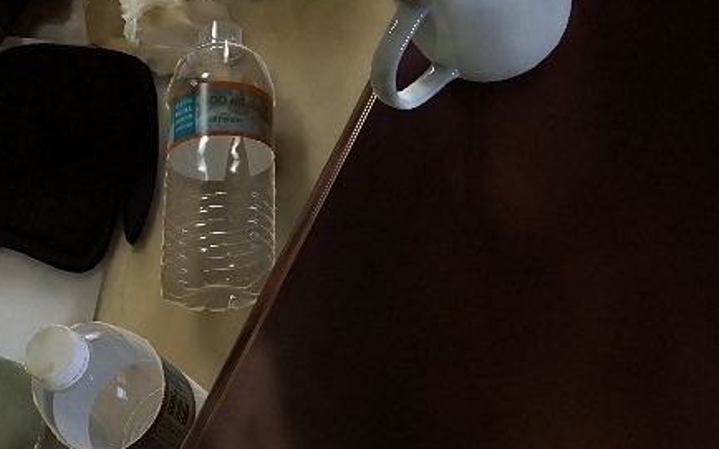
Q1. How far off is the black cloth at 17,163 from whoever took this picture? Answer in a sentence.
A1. In this image, the depth of the black cloth at 17,163 is roughly 34.8 in.

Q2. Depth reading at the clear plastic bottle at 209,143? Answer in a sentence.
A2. The distance from the camera to the clear plastic bottle at 209,143 is 30.5 in.

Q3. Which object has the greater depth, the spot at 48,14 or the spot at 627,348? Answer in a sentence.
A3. Of the two, the spot at 48,14 and the spot at 627,348, the farther is the spot at 48,14.

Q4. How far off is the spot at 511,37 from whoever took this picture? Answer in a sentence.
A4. The image puts the spot at 511,37 at a depth of 22.4 in.

